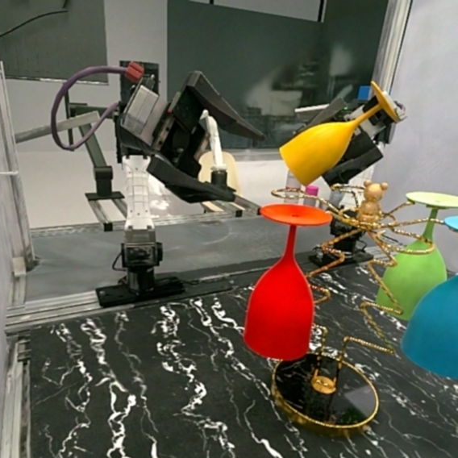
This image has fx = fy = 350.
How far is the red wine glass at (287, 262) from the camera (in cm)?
40.6
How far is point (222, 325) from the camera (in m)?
0.72
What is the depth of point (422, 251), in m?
0.31
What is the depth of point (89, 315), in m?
0.74
